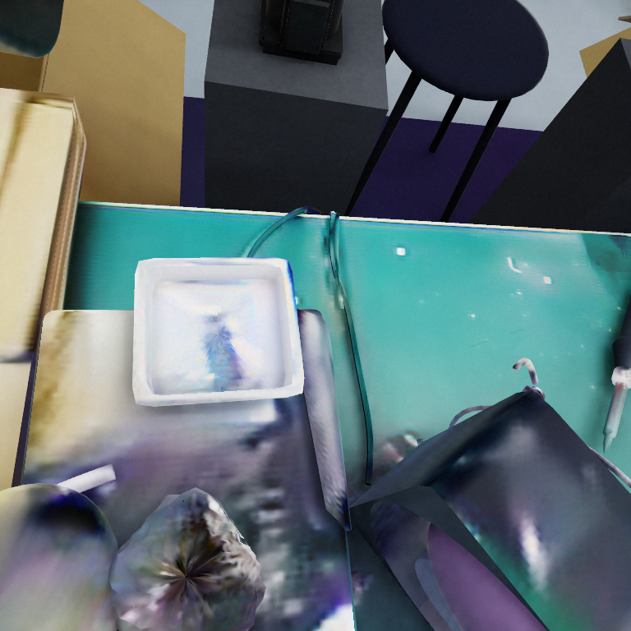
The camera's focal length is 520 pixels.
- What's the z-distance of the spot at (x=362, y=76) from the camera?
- 40.9 cm
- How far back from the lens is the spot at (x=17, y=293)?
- 24.8 cm
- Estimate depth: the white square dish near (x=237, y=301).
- 21.2 cm
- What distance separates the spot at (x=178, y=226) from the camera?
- 32.2 cm
